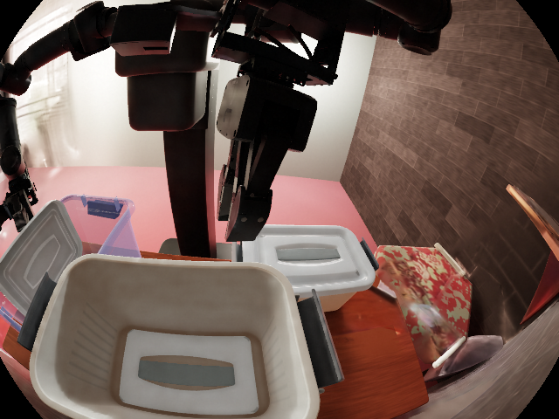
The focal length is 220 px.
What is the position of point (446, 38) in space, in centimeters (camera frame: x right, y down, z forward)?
(113.0, -115.4, 82.7)

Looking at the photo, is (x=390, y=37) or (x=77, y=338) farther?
(x=390, y=37)

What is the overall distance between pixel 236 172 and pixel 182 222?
749mm

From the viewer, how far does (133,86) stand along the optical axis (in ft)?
1.151

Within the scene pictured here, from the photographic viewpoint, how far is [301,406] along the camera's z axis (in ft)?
0.364

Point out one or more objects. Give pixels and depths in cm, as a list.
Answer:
- board (520,192): 37.7 cm
- white box (227,296): 21.5 cm

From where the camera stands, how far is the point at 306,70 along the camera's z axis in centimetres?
14.3

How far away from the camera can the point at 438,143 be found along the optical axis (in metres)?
1.105

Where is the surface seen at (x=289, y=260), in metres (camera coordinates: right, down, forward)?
(0.018, 0.091, 0.382)

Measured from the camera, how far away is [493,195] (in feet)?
2.341

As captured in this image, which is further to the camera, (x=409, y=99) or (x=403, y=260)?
(x=409, y=99)

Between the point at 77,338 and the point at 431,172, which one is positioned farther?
the point at 431,172

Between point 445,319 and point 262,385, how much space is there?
0.793m

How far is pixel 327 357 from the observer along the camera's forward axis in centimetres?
14.2

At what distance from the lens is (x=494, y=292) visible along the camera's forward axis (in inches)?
24.73

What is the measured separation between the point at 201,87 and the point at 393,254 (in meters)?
0.957

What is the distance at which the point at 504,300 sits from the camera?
55.9cm

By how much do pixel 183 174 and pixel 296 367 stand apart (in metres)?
0.704
